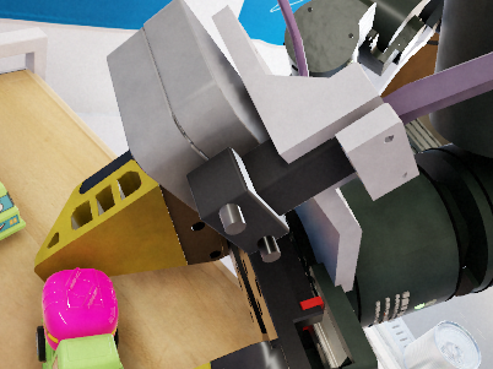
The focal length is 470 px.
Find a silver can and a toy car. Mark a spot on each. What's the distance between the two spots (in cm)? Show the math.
Silver can: at (426, 367), depth: about 65.9 cm
Toy car: at (76, 300), depth: about 16.8 cm
Gap in the image plane: about 36.7 cm
Depth gap = 65.9 - 16.8 = 49.1 cm
Distance = sqrt(gap in the image plane^2 + depth gap^2) = sqrt(36.7^2 + 49.1^2) = 61.3 cm
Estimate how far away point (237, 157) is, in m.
0.10
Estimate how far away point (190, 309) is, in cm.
22.4
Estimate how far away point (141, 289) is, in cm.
22.2
